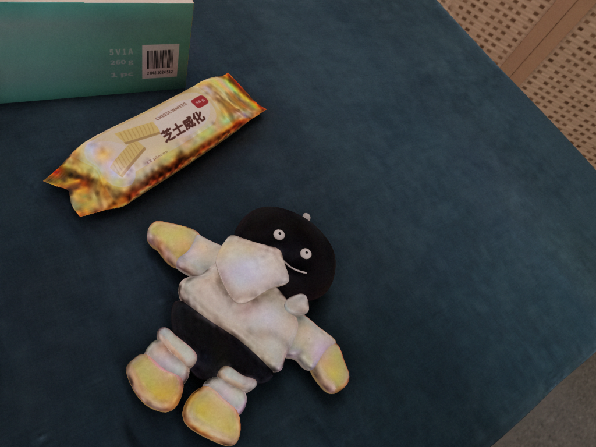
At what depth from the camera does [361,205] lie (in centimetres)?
41.8

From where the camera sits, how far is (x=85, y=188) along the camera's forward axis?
1.081 ft

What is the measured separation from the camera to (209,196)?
0.372 m

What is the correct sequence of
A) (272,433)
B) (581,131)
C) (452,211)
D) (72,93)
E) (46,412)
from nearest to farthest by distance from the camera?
(46,412), (272,433), (72,93), (452,211), (581,131)

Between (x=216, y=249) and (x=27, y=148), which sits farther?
(x=27, y=148)

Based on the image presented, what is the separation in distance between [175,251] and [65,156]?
13.6cm

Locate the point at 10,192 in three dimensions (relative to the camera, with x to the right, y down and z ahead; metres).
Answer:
(-0.220, -0.024, 0.322)

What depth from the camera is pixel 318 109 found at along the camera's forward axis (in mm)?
472

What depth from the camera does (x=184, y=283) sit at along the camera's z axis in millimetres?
291

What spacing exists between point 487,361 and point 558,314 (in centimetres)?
11.2

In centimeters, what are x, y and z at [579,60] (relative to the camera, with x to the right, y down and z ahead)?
(65.3, -37.8, 97.6)

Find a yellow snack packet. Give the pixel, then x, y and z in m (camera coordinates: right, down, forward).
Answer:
[95,167], at (-0.158, -0.043, 0.330)

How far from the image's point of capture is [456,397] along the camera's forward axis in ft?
1.123

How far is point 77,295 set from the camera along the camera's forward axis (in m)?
0.298

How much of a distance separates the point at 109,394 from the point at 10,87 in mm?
263

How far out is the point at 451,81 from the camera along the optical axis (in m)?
0.582

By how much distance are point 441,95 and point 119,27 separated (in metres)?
0.398

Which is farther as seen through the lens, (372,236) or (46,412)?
(372,236)
